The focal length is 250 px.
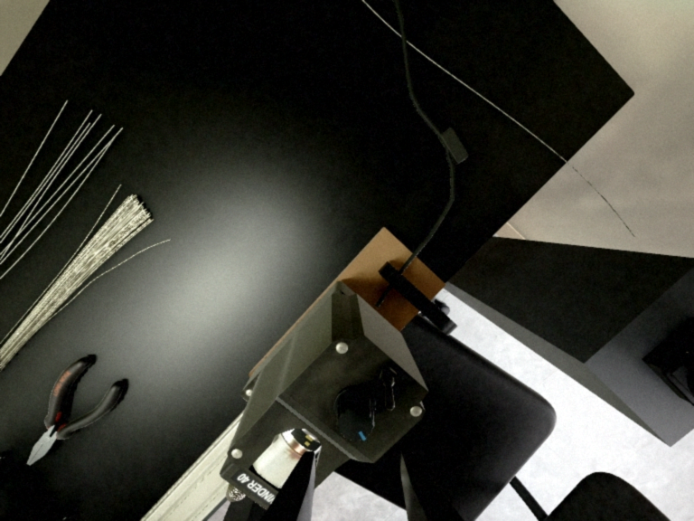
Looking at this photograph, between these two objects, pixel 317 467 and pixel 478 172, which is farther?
pixel 478 172

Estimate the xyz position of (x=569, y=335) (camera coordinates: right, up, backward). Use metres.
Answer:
(0.245, -0.082, -0.279)

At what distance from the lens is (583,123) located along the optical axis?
0.21 metres

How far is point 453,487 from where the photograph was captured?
2.187 ft

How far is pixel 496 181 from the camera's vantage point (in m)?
0.22

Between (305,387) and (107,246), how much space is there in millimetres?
225

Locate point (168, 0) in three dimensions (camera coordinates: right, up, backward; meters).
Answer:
(-0.139, 0.203, -0.198)

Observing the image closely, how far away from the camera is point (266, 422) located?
0.14 m

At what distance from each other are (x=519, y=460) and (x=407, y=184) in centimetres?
82.5

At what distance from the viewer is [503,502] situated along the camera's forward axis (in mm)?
1222

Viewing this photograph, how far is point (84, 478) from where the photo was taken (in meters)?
0.27

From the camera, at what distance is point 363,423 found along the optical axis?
11.8 centimetres

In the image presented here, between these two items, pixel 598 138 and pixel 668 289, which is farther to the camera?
pixel 598 138

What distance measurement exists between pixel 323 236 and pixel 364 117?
10.5cm

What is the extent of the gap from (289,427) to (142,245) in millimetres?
204

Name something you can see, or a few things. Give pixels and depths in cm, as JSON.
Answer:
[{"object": "dark grey cord", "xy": [434, 128], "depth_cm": 20.8}, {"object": "control knob", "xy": [355, 403], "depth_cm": 12.0}, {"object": "pliers", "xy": [74, 368], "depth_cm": 23.4}]

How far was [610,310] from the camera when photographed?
0.26 m

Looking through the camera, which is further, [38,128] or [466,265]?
[466,265]
